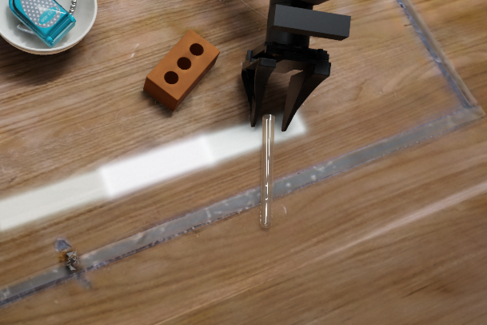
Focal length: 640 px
### Find the true width of the orange brown block.
5.9 cm, roughly.

### How long is the orange brown block in reality?
Maybe 10.7 cm.

### Depth of the clear test tube from the viewer?
82.9 cm.

### I'd like the distance from the camera to the teal flip phone near x=40, y=3.
That's 84.0 cm.

